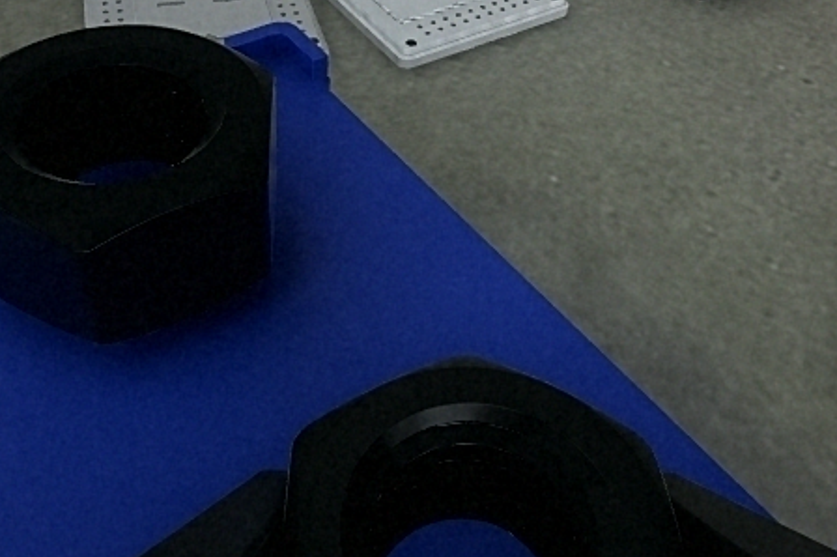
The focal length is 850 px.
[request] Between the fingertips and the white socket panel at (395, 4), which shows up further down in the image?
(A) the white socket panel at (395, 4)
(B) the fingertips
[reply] B
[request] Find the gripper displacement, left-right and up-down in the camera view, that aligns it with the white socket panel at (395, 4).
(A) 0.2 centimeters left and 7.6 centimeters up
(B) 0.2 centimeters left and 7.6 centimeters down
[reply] A
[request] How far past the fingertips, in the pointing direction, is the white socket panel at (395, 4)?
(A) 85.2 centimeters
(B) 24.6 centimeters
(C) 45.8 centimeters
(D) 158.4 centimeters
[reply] B
